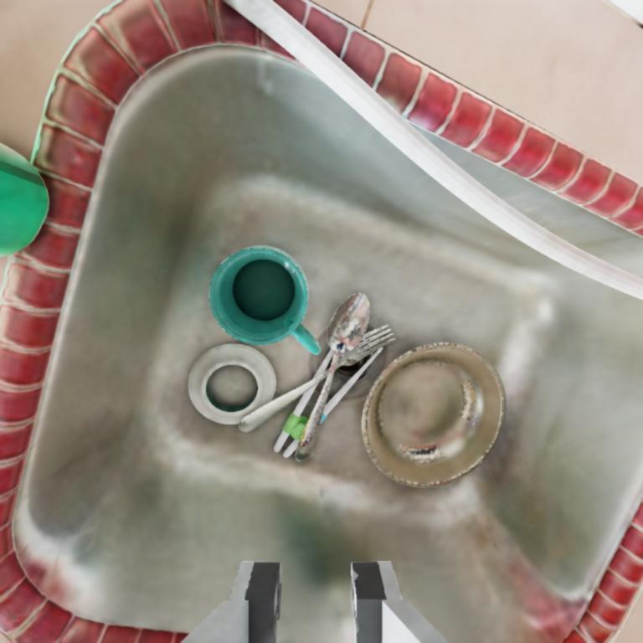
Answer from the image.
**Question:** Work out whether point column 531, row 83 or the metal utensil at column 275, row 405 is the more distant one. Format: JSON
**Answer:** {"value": "metal utensil at column 275, row 405"}

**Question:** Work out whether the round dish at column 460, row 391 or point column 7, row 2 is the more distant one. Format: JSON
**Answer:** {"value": "round dish at column 460, row 391"}

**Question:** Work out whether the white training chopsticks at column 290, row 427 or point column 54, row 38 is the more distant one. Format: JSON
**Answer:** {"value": "white training chopsticks at column 290, row 427"}

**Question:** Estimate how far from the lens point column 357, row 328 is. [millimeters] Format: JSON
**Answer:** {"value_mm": 312}

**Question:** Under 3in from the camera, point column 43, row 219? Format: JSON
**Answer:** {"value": false}

